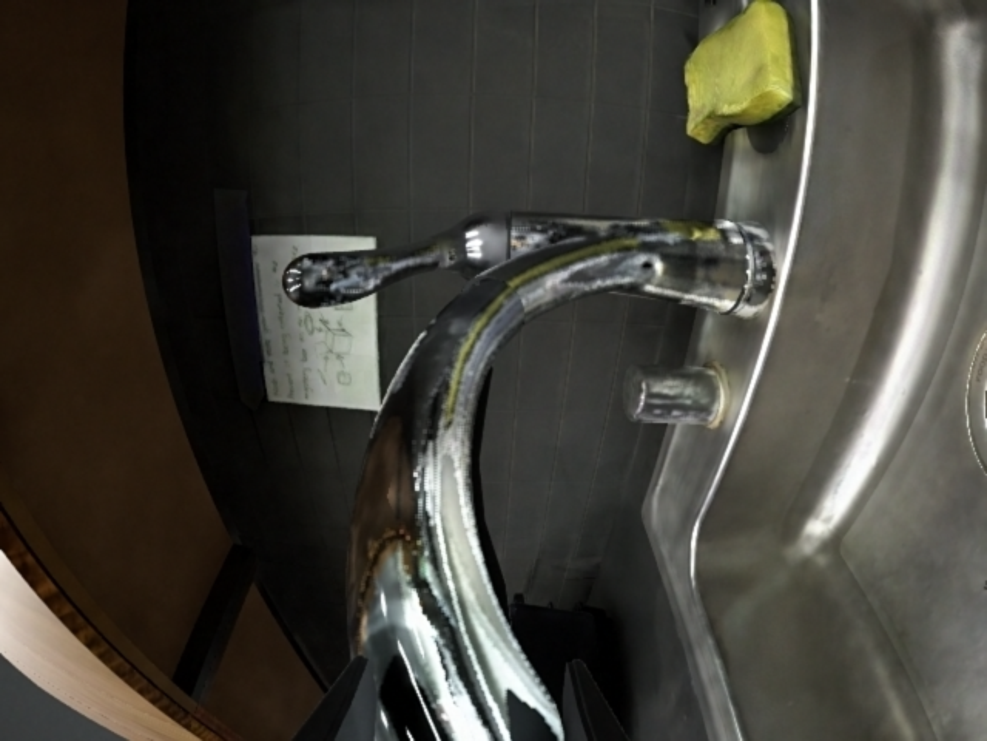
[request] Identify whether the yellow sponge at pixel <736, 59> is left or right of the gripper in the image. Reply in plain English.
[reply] To reach the yellow sponge at pixel <736, 59>, the hand has to go right.
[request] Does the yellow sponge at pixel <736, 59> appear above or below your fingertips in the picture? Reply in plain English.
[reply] In the picture, the yellow sponge at pixel <736, 59> is above the fingertips.
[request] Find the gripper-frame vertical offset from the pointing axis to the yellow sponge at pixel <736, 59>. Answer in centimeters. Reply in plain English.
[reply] In the gripper frame, the vertical correction needed to align with the yellow sponge at pixel <736, 59> is 23.4 centimetres up.
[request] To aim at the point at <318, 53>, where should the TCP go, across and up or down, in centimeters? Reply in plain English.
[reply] The end effector points straight at the point at <318, 53> after shifting 14.0 centimetres left and 30.6 centimetres up.
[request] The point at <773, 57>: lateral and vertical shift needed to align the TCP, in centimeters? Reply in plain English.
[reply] For the TCP to aim directly at the point at <773, 57>, the required in-plane correction is 15.6 centimetres right and 22.0 centimetres up.
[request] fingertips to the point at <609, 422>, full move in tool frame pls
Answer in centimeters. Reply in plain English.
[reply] The fingertips will meet the point at <609, 422> after a gripper-frame move of 12.7 centimetres right, 2.1 centimetres down and 38.7 centimetres forward.
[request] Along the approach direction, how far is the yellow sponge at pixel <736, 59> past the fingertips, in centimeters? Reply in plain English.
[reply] The remaining forward travel before the fingers are even with the yellow sponge at pixel <736, 59> is 13.8 centimetres.
